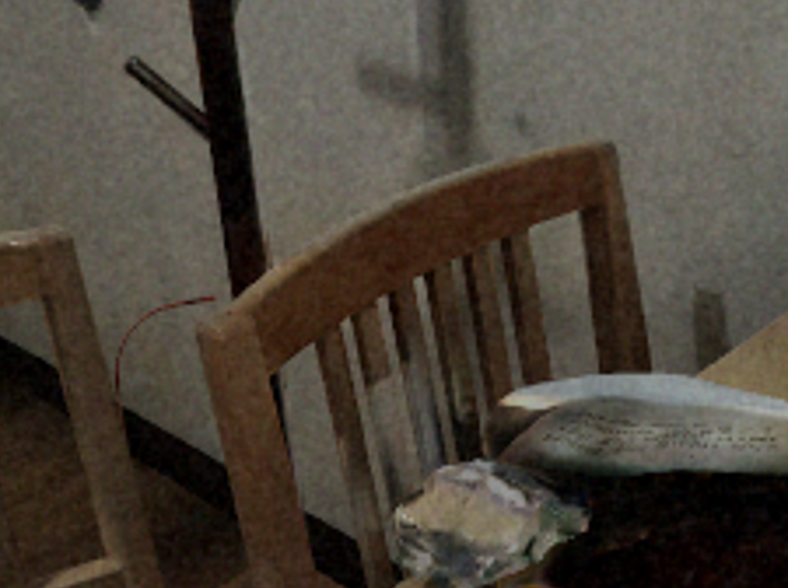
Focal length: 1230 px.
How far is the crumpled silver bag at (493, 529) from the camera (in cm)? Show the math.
Real size ≈ 6.7 cm
Opposite edges: (467, 462), (510, 573)
Size in pixels = √((510 - 467)² + (573 - 462)²) = 119 px
Distance from the camera = focal length · real size / size in pixels = 1230 · 6.7 / 119 = 69.3 cm
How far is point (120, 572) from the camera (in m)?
1.099
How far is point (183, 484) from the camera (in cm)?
221.4
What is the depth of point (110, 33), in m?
1.894
